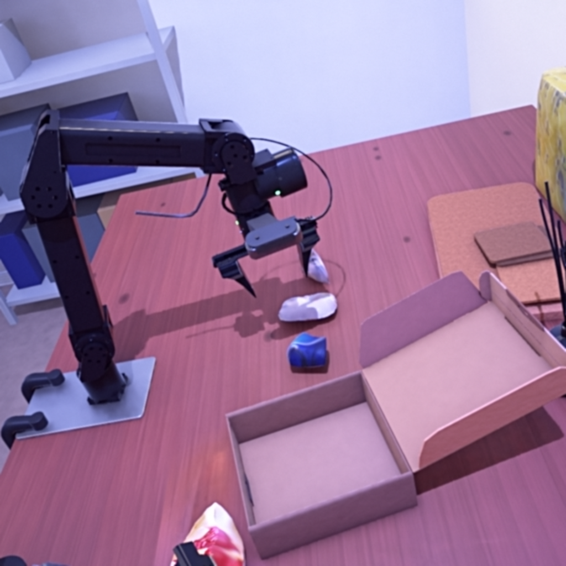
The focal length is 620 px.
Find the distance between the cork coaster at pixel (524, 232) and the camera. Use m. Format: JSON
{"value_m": 1.07}
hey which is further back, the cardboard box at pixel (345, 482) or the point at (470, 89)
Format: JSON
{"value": "point at (470, 89)"}
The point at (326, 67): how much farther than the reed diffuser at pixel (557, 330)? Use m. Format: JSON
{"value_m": 1.66}
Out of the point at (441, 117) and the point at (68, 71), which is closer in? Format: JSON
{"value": "point at (68, 71)"}
